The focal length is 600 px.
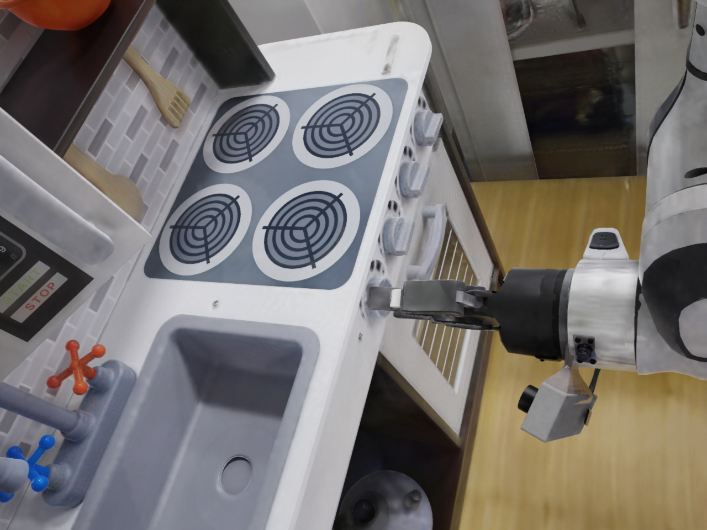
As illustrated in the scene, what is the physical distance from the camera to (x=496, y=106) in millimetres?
1136

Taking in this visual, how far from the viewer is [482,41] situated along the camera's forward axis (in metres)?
1.013

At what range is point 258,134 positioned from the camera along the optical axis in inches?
27.08

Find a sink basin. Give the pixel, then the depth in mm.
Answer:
(189, 447), 592 mm

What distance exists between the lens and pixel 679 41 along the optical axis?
92.6 cm

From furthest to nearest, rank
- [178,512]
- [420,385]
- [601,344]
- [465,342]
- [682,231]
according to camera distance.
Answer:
[465,342], [420,385], [178,512], [601,344], [682,231]

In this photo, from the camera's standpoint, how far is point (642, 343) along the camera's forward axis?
1.405ft

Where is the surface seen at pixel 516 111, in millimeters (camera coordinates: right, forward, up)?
(310, 1133, 292)

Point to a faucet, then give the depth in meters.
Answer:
[27,406], 0.480 meters

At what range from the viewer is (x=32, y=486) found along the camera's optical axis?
472 mm

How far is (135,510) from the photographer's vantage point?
54.7 centimetres

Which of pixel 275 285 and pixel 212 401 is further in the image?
pixel 212 401

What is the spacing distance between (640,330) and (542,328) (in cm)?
7.1

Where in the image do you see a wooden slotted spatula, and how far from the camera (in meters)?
(166, 96), 0.679 meters

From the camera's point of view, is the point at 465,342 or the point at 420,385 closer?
the point at 420,385

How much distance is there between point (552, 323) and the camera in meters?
0.463

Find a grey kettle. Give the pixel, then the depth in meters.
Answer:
[412, 504], 0.766 meters

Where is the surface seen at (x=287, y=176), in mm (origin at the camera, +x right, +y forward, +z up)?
(-70, 631, 93)

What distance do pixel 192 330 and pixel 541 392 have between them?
0.323 meters

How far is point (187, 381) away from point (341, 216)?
0.227 meters

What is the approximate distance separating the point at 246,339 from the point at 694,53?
406 millimetres

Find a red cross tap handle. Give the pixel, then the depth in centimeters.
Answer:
(82,388), 50.9 centimeters

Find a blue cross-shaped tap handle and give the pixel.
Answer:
[38,480]
